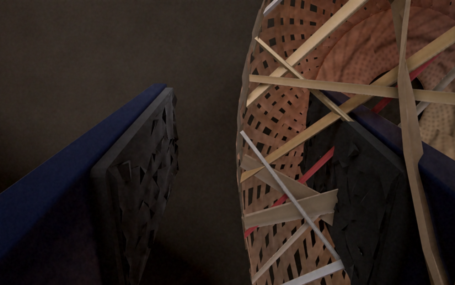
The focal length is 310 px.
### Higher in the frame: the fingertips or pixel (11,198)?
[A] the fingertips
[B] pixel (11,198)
A

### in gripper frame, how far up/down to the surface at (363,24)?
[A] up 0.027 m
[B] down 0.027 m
A

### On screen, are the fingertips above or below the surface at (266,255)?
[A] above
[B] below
A

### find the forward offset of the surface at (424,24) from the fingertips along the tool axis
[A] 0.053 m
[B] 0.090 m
B

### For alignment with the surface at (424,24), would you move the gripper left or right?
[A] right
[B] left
A

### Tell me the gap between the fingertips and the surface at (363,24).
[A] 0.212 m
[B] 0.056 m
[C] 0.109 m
C

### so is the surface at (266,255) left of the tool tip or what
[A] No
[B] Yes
A

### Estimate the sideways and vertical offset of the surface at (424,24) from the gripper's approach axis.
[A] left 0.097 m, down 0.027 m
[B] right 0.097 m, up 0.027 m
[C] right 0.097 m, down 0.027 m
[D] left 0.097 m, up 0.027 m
B

